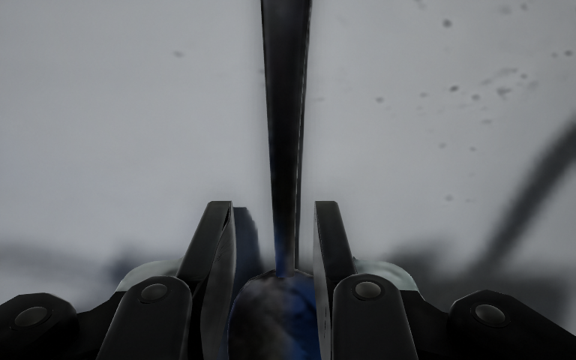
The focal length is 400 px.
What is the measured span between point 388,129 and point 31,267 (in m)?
0.13

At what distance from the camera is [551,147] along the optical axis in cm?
12.1

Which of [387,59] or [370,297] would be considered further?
[387,59]

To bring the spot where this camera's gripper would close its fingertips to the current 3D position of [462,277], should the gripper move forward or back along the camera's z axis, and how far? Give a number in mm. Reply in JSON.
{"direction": "forward", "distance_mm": 24}

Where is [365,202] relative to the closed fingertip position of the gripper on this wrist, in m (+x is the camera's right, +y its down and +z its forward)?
(0.028, -0.007, 0.012)

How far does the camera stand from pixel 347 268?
79 millimetres

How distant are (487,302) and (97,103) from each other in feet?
0.36

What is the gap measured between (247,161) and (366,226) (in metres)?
0.04

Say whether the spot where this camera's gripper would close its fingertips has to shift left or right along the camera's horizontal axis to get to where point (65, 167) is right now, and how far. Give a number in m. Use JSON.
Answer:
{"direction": "left", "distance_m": 0.065}

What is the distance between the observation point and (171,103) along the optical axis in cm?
11.5

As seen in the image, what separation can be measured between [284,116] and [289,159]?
0.48 inches

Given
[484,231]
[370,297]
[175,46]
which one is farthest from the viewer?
[484,231]

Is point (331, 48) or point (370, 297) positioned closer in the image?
point (370, 297)

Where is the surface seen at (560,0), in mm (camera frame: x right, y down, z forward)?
(74, -48, 107)

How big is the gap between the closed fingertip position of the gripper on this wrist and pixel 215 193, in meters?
0.02

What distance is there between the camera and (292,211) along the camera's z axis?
0.385ft

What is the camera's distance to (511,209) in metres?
0.13

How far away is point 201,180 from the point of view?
0.12 meters

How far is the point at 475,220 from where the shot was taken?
13.0 cm

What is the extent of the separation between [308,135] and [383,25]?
3.6 cm

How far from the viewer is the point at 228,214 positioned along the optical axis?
10.6 centimetres

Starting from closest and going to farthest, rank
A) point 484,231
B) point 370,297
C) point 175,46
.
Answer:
1. point 370,297
2. point 175,46
3. point 484,231

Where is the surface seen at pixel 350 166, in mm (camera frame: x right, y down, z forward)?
(19, -4, 123)

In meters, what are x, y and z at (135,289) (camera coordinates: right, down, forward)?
(-0.027, 0.019, 0.069)

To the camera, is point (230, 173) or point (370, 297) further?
point (230, 173)

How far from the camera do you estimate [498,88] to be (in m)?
0.11
